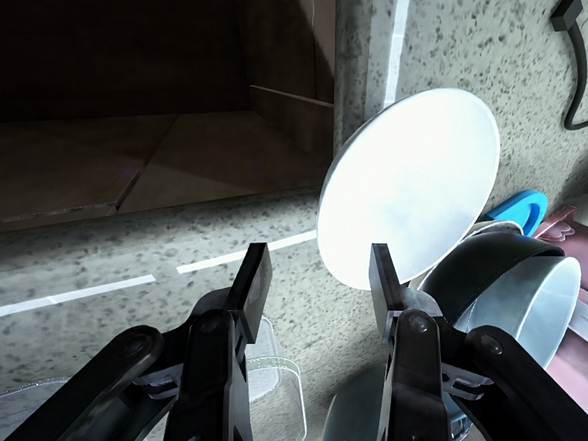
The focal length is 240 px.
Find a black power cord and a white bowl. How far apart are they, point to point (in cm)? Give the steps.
Black power cord: at (567, 16), depth ≈ 18.0 cm
White bowl: at (412, 148), depth ≈ 17.3 cm
Gap in the image plane ≈ 15.8 cm
Depth gap = 18.0 - 17.3 = 0.7 cm
Distance = √(gap in the image plane² + depth gap²) = √(15.8² + 0.7²) = 15.8 cm
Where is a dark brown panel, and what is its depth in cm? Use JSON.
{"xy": [290, 55], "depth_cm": 35.1}
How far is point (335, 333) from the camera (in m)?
0.288
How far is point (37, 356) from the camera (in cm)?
15.5
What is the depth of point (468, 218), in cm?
17.4
